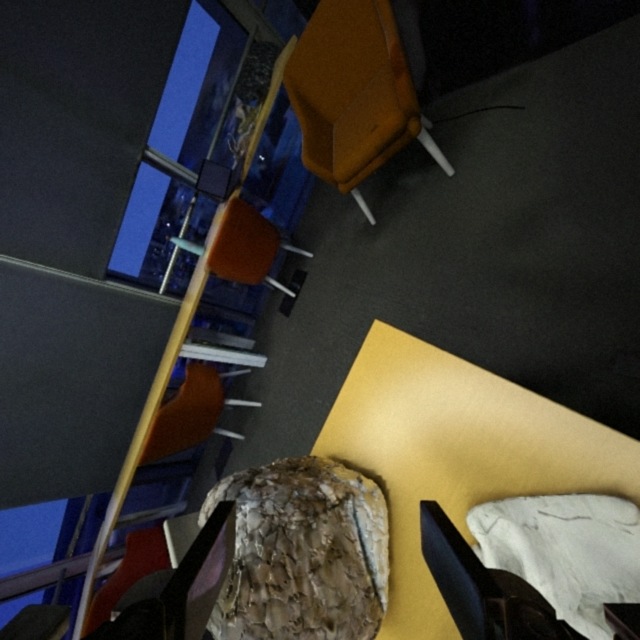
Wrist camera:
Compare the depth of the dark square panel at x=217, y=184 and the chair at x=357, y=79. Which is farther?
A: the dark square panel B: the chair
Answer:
A
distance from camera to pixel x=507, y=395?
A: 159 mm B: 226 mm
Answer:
B
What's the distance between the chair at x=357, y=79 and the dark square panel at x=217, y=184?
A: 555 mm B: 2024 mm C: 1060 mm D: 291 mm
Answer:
C
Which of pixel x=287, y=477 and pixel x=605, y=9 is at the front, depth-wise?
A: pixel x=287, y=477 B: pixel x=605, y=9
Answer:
A
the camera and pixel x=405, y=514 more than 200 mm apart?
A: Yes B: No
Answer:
A
